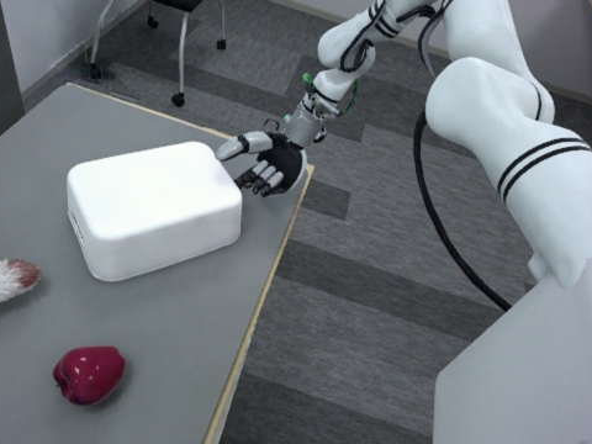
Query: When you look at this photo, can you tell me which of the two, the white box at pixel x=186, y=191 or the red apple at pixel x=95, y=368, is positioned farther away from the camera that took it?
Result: white box
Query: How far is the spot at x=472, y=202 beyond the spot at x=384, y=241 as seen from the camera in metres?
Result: 0.35
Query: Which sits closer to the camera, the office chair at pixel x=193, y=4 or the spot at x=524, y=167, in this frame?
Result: spot at x=524, y=167
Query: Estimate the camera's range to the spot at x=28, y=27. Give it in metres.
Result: 2.02
